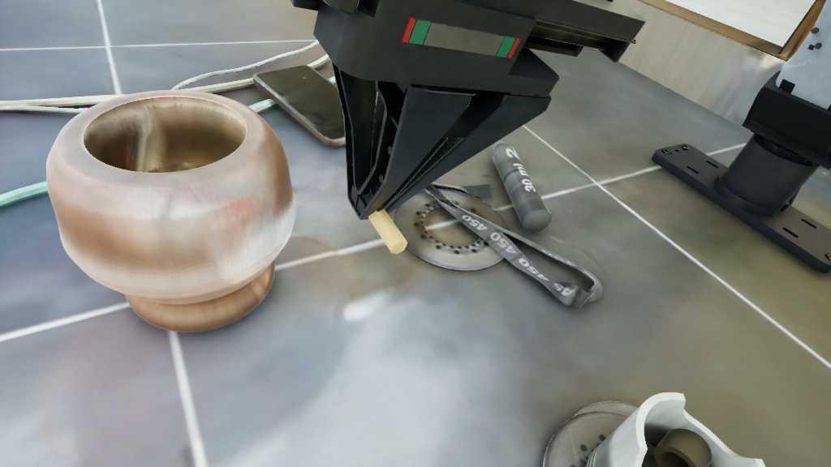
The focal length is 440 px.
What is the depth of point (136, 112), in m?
0.238
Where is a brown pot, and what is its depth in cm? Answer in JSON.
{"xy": [190, 250], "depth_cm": 20.4}
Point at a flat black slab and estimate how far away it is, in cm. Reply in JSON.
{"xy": [286, 92], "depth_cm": 46.9}
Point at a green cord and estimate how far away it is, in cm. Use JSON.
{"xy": [16, 194], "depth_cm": 31.3}
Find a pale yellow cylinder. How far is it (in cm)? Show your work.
Location: (389, 227)
Endpoints: (375, 211), (401, 251)
Apparent size = √((401 − 375)² + (251 − 211)²) = 48 px
Actual size ≈ 1.9 cm
Depth = focal length × actual size ÷ apparent size = 440 × 1.9 ÷ 48 = 17.4 cm
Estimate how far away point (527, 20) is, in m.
0.106
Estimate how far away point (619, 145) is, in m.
0.537
